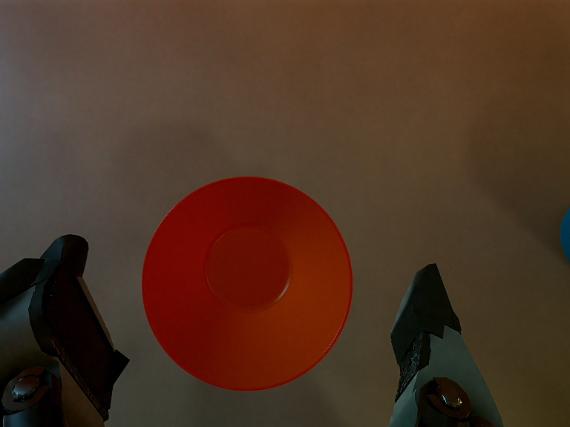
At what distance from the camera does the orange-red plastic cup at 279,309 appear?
186 mm
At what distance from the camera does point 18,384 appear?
60 mm
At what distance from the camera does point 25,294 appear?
71 mm
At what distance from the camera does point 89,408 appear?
82 mm
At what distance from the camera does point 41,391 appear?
60 mm
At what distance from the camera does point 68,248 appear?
82 mm
